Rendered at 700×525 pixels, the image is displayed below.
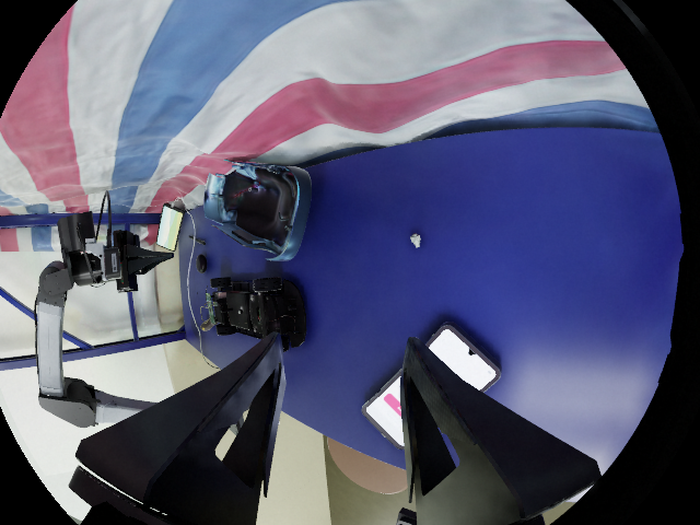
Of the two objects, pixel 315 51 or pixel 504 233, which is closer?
pixel 315 51

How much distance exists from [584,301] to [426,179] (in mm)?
191

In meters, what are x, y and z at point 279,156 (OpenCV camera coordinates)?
(-0.102, -0.152, 0.346)

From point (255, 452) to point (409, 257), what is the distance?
0.734 feet

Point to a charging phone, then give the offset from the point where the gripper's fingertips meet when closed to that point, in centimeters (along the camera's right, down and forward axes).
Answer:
[174, 219], offset (-51.0, -16.1, 53.8)

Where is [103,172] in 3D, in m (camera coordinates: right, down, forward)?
(-0.354, -0.129, 0.238)

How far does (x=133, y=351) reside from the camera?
0.63 m

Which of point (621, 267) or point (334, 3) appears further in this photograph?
point (621, 267)

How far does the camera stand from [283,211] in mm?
331

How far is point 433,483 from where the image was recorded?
61mm

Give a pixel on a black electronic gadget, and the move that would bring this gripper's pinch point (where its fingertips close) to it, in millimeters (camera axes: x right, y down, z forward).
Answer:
[280,314], offset (-95, 39, 257)

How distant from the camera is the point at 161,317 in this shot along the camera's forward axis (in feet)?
2.36

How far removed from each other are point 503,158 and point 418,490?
24.7cm

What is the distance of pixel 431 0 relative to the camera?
63mm

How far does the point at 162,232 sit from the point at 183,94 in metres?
0.66

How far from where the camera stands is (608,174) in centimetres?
13.6

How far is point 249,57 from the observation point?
14.2 cm

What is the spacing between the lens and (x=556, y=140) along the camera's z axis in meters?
0.16

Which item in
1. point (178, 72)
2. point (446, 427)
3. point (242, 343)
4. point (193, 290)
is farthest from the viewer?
point (193, 290)
